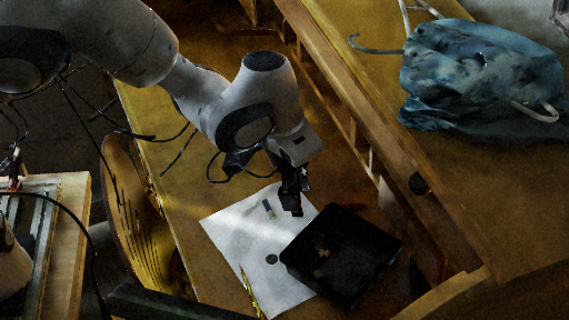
> I'm curious how wide the black square tray @ 352,268 is.
(A) 0.32m (B) 0.18m (C) 0.57m
(B)
> Guess how far the black square tray @ 352,268 is from the lens.
(A) 1.54m (B) 0.77m
(A)
